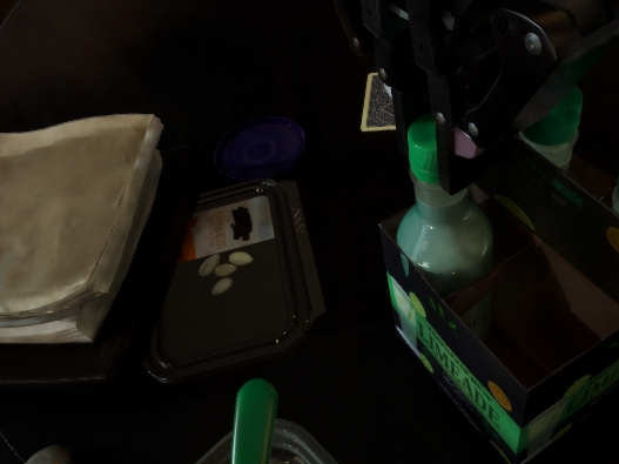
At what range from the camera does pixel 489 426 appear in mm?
300

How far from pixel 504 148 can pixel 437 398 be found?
0.555ft

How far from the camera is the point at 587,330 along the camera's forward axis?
0.27 meters

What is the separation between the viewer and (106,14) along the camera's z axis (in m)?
0.80

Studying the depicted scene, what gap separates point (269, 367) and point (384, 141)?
23.1 cm

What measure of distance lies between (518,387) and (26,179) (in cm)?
38.7

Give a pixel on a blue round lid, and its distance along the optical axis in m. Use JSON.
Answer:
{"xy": [281, 135], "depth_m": 0.542}

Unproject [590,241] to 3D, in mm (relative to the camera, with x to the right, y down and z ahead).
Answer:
(116, 4, 231)

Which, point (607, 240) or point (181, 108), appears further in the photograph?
point (181, 108)

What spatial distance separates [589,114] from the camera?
0.47 m

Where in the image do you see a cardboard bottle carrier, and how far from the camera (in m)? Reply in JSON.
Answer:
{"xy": [559, 297], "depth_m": 0.279}

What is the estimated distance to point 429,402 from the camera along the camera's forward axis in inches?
13.71

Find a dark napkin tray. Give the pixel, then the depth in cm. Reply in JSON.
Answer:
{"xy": [79, 365], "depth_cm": 37.6}

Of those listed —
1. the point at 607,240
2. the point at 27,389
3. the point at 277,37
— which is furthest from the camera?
the point at 277,37

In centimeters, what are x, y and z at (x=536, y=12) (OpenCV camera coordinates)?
(5.6, -5.4, 14.0)

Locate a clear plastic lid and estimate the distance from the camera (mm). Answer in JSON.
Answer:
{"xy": [195, 333], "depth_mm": 414}

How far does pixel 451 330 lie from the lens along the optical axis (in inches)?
10.69

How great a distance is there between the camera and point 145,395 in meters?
0.40

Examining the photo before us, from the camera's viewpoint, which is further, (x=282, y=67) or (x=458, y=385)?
(x=282, y=67)

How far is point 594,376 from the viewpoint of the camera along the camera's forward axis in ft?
0.86

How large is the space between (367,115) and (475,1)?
0.38 meters
